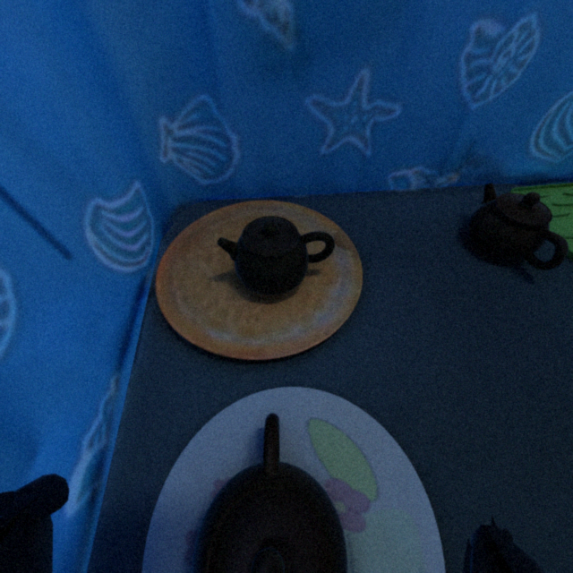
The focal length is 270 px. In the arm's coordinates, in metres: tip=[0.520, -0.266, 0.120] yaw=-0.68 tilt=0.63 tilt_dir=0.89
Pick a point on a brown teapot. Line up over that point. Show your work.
Brown teapot: pixel (273, 471)
Going straight down, the gripper lands at: (273, 504)
Offset right in the image ~ -0.001 m
Offset up in the image ~ 0.014 m
Image right, in the arm's axes = (cos(yaw), sin(yaw)) = (cos(-0.68), sin(-0.68)) = (0.778, -0.629)
Image up, in the arm's axes = (-sin(yaw), cos(yaw)) = (0.629, 0.778)
Move = offset right * image right + offset up * image up = -0.001 * (0.778, -0.629) + 0.014 * (0.629, 0.778) = (0.008, 0.012) m
Target = tip + move = (0.520, -0.266) + (0.008, 0.012) = (0.528, -0.254) m
Distance to move = sqrt(0.008**2 + 0.012**2) = 0.014 m
Lined up to begin with (within 0.02 m)? 0.014 < 0.02, so yes
